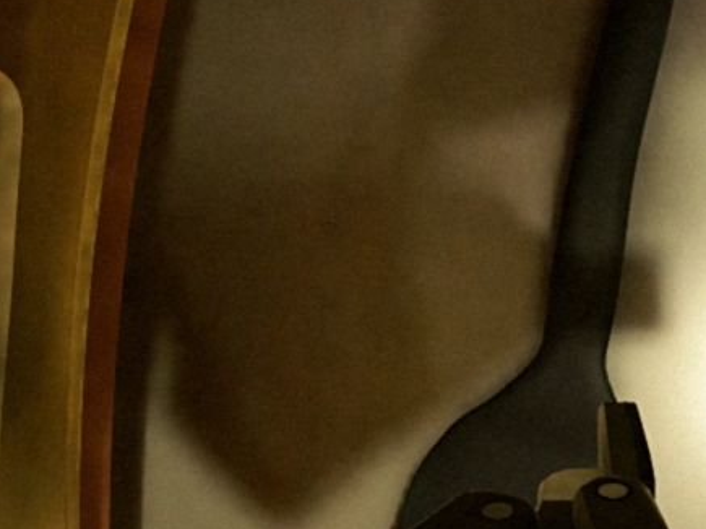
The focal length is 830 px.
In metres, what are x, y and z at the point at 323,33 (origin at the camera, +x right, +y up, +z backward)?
(-0.013, 0.091, -0.320)

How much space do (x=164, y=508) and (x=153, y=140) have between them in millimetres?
157

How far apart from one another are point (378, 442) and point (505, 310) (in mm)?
72

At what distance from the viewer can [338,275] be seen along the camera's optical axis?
320mm

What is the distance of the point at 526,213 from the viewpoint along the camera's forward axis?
0.299m

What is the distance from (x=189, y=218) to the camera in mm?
338

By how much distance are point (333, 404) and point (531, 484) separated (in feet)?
0.273

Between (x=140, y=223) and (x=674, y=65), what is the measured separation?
222 mm

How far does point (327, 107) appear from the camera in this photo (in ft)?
1.050

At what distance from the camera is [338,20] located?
318 mm

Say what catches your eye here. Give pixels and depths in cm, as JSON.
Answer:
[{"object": "black spatula", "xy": [489, 438], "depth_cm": 30.1}]

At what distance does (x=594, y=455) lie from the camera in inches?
11.35

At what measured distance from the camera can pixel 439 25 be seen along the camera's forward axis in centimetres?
30.6

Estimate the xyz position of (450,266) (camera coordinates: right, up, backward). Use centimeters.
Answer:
(3.6, -0.1, -30.8)

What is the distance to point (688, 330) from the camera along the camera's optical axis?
0.283m
